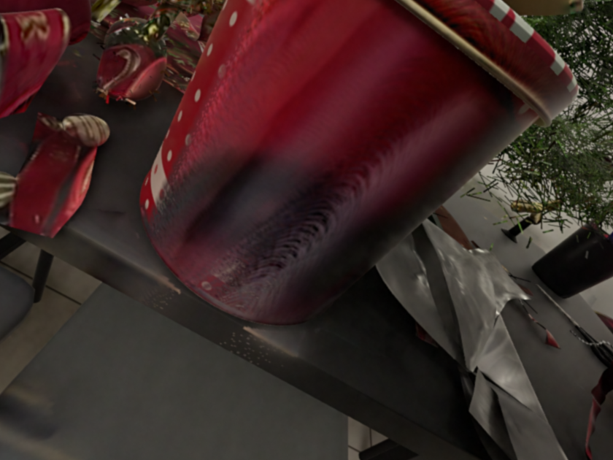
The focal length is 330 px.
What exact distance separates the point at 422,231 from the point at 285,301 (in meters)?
0.25

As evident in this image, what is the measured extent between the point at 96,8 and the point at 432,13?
30.4cm

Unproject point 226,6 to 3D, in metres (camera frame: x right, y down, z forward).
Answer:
(-0.035, -0.097, 0.133)

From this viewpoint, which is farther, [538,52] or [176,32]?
[176,32]

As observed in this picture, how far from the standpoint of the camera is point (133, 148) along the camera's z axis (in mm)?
219

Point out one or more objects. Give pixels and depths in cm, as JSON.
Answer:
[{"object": "silver ribbon bow", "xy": [471, 290], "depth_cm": 29.4}]

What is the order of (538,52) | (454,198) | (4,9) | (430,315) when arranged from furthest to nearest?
(454,198)
(430,315)
(4,9)
(538,52)

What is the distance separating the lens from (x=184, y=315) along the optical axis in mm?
180

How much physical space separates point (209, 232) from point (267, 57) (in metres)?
0.08

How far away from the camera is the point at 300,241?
0.484ft

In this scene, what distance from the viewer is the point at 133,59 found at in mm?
215

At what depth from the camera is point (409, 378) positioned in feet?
0.76

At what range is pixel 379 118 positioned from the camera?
4.47 inches

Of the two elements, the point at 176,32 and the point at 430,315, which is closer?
the point at 430,315

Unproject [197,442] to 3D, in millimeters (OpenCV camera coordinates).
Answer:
(-133, 249, 407)

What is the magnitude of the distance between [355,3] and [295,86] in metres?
0.03

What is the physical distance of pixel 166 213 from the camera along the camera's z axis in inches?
6.49

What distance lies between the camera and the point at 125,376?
1.319 feet
